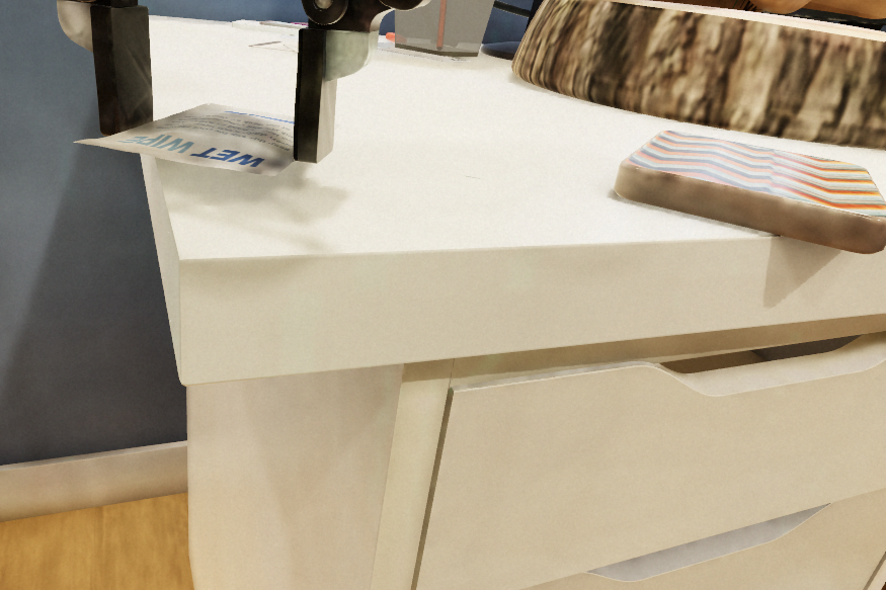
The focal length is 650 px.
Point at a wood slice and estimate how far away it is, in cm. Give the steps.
Location: (805, 78)
Edges: (696, 124), (712, 7)
Size in pixels = sqrt((712 - 696)^2 + (124 - 7)^2) = 118 px
Physical size: about 7.5 cm
Depth = focal length * physical size / size in pixels = 650 * 7.5 / 118 = 41.3 cm
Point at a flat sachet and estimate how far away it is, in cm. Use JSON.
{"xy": [251, 151], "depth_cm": 19.0}
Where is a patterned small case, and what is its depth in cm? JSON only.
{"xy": [838, 217], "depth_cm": 19.5}
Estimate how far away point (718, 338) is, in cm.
23.9
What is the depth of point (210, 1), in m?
0.813
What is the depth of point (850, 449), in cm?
30.9
